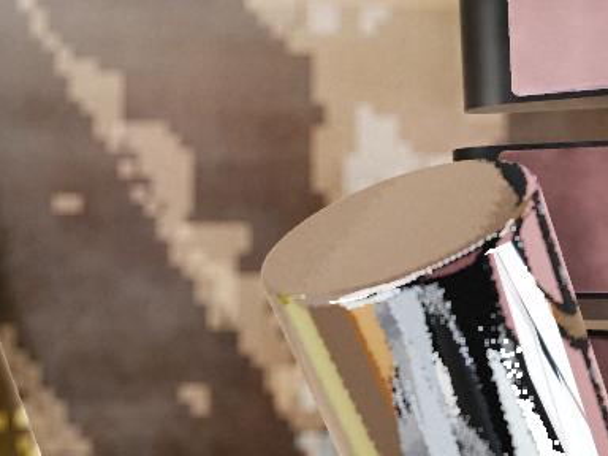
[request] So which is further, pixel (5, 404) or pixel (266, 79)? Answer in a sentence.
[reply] Pixel (266, 79) is further.
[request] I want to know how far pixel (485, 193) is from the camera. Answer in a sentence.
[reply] I'd estimate 0.105m.
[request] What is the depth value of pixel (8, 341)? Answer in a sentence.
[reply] The camera is 0.169m from pixel (8, 341).
